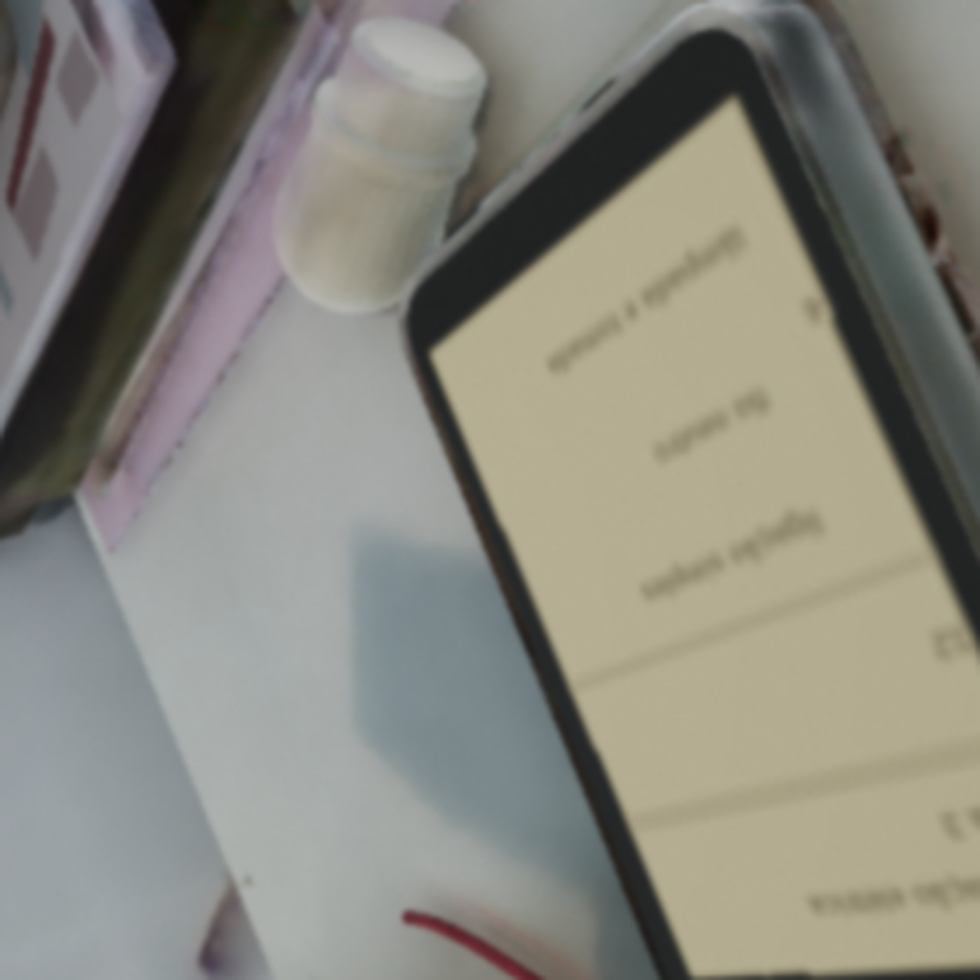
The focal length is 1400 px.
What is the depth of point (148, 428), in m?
0.350
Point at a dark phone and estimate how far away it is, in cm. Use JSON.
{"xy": [838, 495], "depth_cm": 16.2}
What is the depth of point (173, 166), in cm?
24.3
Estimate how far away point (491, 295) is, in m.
0.202
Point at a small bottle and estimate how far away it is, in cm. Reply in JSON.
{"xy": [404, 159], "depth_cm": 21.2}
